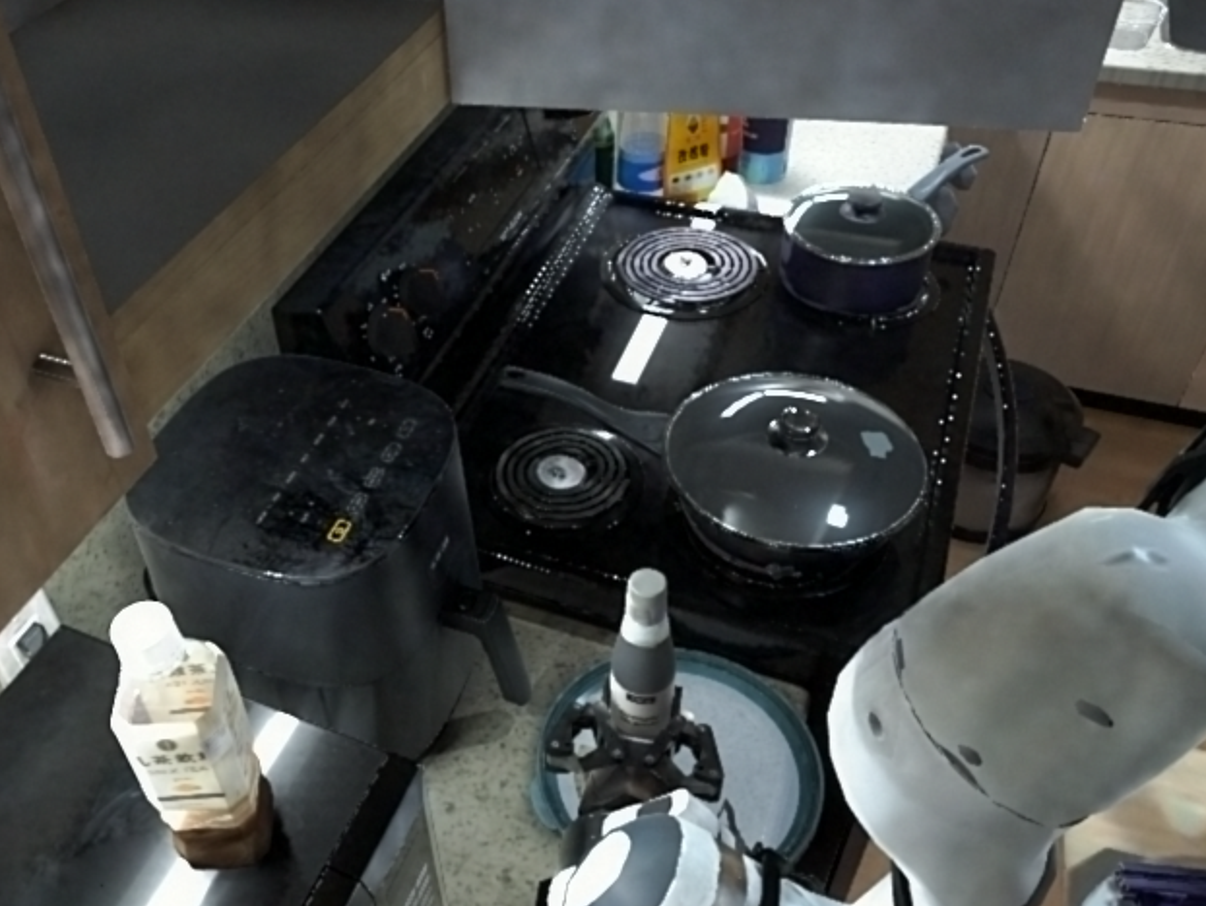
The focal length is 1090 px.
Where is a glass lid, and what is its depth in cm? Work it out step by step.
Location: (859, 218)
Endpoints: (785, 222), (937, 222)
Apparent size = 937 − 785 = 152 px
True size ≈ 18.7 cm
Distance from the camera = focal length × true size ÷ apparent size = 1090 × 18.7 ÷ 152 = 134.1 cm
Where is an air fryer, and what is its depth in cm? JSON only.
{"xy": [388, 716], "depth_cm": 97.8}
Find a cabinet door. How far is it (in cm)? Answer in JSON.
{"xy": [1079, 313], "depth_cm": 234.3}
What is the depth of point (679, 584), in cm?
112.2
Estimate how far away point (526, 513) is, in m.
1.198
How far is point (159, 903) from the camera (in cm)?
68.0
